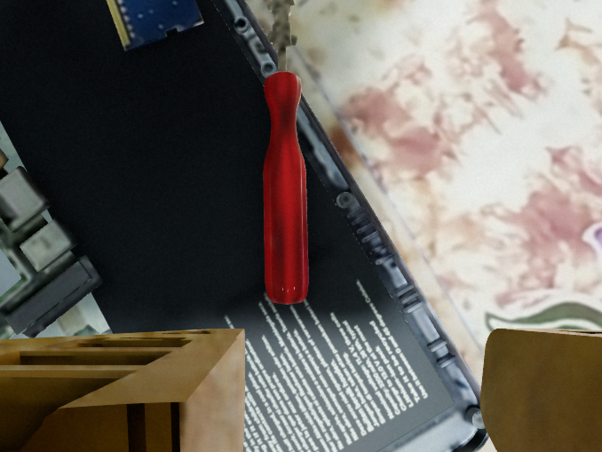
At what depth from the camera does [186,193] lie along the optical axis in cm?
15.9

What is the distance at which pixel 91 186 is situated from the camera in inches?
6.13

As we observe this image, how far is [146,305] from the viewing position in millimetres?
154

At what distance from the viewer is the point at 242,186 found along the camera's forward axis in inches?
6.36

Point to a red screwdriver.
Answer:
(285, 194)

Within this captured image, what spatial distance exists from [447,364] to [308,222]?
67mm

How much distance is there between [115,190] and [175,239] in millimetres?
27

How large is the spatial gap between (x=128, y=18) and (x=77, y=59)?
2.3 centimetres

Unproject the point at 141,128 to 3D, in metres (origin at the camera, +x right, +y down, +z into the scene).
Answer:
(-0.055, -0.034, 0.159)

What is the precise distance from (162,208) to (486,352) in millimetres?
115

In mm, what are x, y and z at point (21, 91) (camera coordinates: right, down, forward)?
(-98, -47, 156)

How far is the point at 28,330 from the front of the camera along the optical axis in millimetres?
144

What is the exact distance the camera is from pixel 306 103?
17.1 cm

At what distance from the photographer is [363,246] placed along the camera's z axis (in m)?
0.174

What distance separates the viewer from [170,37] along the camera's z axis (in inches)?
6.44
